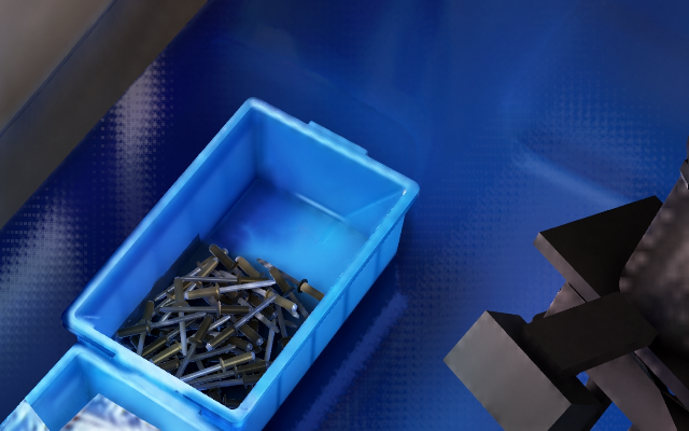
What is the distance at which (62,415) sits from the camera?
0.83 m

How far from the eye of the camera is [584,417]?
0.61 metres

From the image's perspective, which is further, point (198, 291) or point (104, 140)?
point (104, 140)

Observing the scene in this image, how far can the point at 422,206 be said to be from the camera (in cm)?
93.0

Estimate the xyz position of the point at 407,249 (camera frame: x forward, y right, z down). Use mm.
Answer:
(916, 30, 16)

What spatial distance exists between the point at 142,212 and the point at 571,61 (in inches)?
9.22

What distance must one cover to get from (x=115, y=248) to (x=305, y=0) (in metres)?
0.18

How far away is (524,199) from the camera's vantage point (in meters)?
0.93

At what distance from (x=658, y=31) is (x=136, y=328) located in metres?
0.32

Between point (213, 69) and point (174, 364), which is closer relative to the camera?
point (174, 364)

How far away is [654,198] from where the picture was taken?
2.345 feet

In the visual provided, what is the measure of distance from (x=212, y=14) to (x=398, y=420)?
0.834 ft

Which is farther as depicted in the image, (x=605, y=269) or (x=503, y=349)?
(x=605, y=269)

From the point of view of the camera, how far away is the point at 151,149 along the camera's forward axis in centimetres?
94.5

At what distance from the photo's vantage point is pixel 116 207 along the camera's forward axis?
925 millimetres

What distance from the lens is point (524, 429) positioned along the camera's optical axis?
23.62 inches

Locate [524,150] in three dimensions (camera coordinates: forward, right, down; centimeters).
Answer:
(95.1, 8.9, -3.2)
